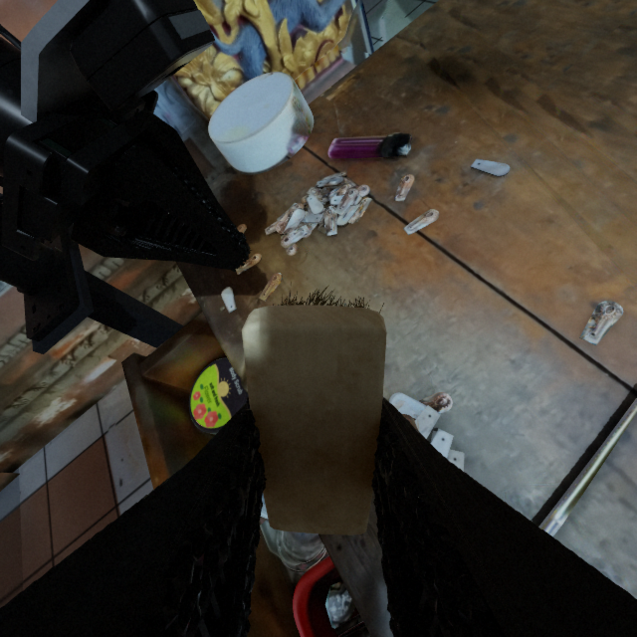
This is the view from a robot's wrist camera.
Tell me if the purple lighter near <351, 146> is nearer to the camera than 700 millimeters. Reply YES or NO. Answer: YES
How do the wooden brush near <321, 480> and the long shiny metal strip near <584, 477> compare, which is closer to the camera? Answer in a sentence. Answer: The wooden brush is nearer the lens.
What distance separates the point at <323, 210> from the camera? Tell me briefly. Answer: 312 millimeters or so.
What depth does the camera see the point at <479, 563> at? Tell me briefly. Answer: Roughly 41 millimeters.
Which is further into the scene, the point at <202, 187> or the white round plastic container near <273, 125>? Answer in a sentence. Answer: The white round plastic container near <273, 125> is more distant.
Give the depth of the point at <201, 314> relative to the camera. Answer in a sentence. Answer: Its depth is about 400 millimeters.
